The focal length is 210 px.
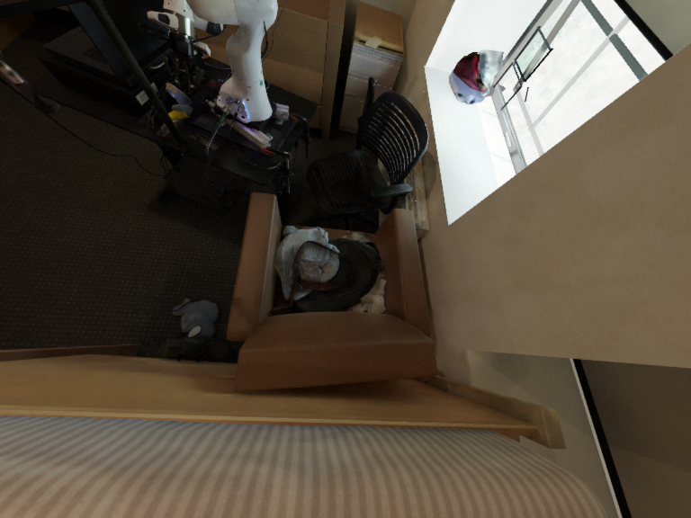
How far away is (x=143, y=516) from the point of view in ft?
0.687

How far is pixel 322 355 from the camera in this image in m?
0.590

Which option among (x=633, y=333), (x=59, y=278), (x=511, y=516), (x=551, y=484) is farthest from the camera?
(x=59, y=278)

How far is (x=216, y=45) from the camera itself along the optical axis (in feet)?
4.572

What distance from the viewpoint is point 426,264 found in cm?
112.9

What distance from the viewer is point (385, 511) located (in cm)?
24.7

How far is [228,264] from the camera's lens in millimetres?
1459

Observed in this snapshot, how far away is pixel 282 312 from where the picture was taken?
3.268 feet

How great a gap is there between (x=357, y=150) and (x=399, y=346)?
1271mm

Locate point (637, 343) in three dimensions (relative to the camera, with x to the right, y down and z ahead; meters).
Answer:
(0.546, 0.159, 0.390)

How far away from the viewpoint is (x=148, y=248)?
4.577ft

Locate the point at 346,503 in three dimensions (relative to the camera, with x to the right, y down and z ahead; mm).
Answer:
(2, 287, 245)

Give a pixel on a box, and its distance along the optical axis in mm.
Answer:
(103, 89), 815 mm

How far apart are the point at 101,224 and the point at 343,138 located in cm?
200.1

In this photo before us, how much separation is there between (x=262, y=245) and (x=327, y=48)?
1.472 metres

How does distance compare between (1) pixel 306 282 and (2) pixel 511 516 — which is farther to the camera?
(1) pixel 306 282

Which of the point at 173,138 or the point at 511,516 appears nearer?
the point at 511,516

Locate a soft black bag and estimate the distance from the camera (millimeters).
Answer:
(363, 254), 1024 millimeters

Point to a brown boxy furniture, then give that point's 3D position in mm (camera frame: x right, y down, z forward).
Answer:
[273,350], at (-197, 252, 574)

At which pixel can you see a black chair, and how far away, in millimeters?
(344,189), 1366 millimeters

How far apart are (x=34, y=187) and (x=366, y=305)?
2.315 m
